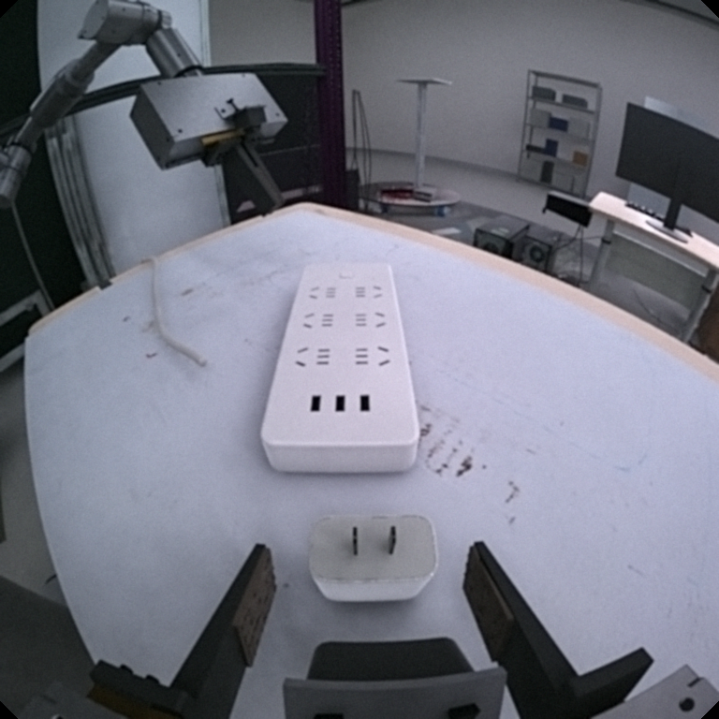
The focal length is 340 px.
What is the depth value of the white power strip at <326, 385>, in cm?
20.4 centimeters

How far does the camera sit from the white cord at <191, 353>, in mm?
249 millimeters

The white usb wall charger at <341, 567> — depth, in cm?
10.6 centimeters

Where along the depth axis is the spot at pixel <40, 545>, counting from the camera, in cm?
61.4 centimeters

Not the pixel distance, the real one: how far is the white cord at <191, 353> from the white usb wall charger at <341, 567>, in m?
0.207 meters

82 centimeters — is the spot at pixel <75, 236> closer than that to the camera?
No

